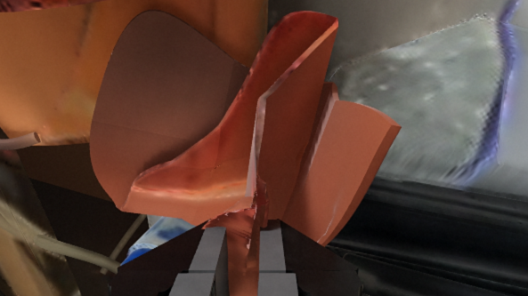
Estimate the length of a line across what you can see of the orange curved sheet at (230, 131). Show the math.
Actual span ≈ 12.1 cm
Edge pixels: (165, 216), (322, 13)
Span in pixels = √((322 - 165)² + (216 - 13)²) = 257 px
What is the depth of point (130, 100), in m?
0.168
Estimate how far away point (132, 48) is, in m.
0.157
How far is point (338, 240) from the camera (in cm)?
20.7
